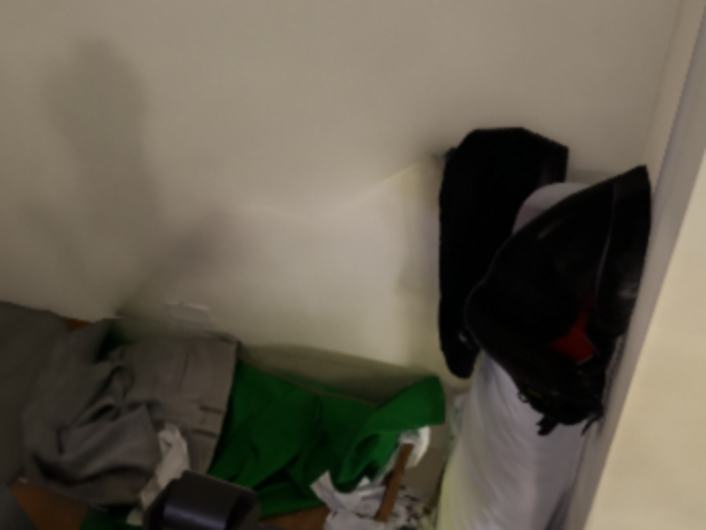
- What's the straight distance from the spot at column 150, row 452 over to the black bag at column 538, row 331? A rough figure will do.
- About 1.1 metres
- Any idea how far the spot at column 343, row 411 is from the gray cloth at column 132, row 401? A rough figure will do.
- About 0.5 metres
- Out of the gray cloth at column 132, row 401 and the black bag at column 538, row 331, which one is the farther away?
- The gray cloth
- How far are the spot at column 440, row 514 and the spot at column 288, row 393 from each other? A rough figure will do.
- About 0.5 metres
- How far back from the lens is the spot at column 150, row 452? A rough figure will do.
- About 2.0 metres
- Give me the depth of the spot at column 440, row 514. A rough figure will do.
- About 2.1 metres
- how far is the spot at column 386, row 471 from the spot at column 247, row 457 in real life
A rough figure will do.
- About 0.3 metres
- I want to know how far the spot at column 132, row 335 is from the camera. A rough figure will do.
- About 2.2 metres
